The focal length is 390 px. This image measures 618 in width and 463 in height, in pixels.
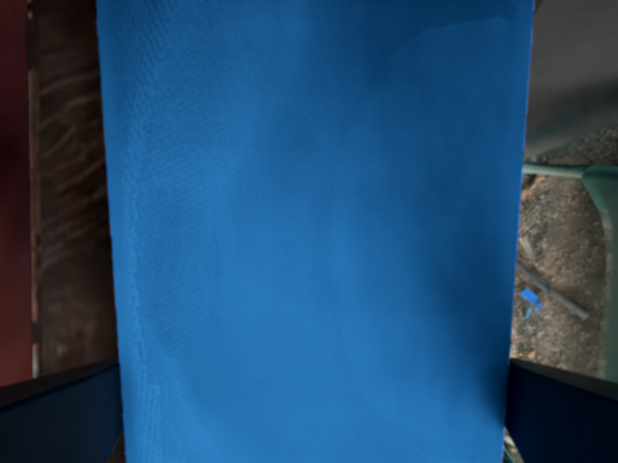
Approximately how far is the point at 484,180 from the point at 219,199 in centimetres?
4.9

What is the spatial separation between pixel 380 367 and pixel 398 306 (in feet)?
0.039

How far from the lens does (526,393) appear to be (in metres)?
0.068

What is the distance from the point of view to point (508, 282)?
7.3 cm

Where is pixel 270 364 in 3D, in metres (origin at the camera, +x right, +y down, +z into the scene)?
(-0.007, 0.025, 0.073)

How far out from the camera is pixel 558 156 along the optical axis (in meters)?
0.650

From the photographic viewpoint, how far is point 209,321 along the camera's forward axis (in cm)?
7.3

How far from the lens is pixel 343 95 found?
0.070 metres

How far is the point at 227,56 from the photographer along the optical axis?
0.070 metres

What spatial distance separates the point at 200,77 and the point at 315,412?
0.066 metres

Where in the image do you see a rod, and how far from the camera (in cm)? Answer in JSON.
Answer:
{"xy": [557, 297], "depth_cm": 65.2}

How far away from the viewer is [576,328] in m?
0.661

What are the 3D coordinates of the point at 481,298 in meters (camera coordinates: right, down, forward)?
(0.032, 0.013, 0.073)

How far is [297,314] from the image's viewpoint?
0.073m

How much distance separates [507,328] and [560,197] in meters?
0.701
